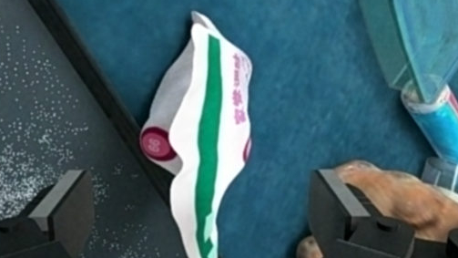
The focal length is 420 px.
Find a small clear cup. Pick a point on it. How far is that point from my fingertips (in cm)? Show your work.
Where the fingertips would meet: pixel (201, 192), depth ≈ 15.1 cm
Small clear cup: pixel (438, 174), depth ≈ 50.8 cm
Forward = object depth - fingertip depth = 50.8 - 15.1 = 35.7 cm
Right of the fingertips ≈ 28.2 cm
Down from the fingertips ≈ 4.5 cm
Straight-line distance = sqrt(forward^2 + right^2 + down^2) = sqrt(35.7^2 + 28.2^2 + 4.5^2) = 45.7 cm
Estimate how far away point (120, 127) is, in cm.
27.5
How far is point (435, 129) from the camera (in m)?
0.477
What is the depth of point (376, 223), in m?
0.104
